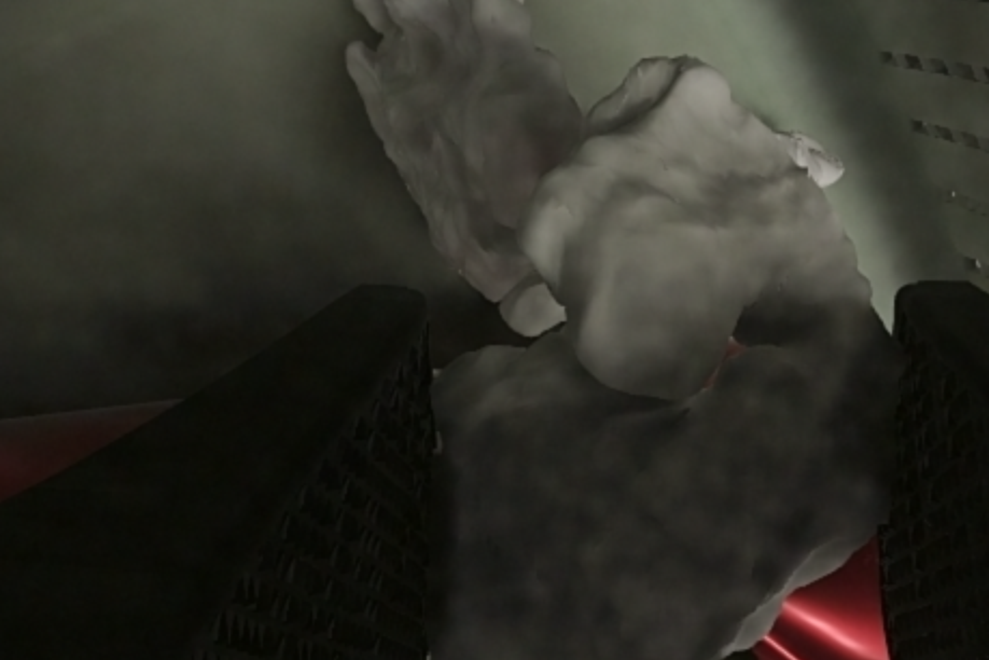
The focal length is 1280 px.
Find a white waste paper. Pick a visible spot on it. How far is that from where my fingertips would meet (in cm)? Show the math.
Where the fingertips would meet: at (655, 428), depth ≈ 9.1 cm
White waste paper: at (589, 592), depth ≈ 7.5 cm
Ahead = object depth - fingertip depth = 7.5 - 9.1 = -1.6 cm
Right of the fingertips ≈ -0.4 cm
Down from the fingertips ≈ 0.8 cm
Total distance = sqrt(ahead^2 + right^2 + down^2) = sqrt((-1.6)^2 + (-0.4)^2 + 0.8^2) = 1.8 cm
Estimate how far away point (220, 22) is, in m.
0.14
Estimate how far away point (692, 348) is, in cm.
6.9
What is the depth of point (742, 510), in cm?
7.3
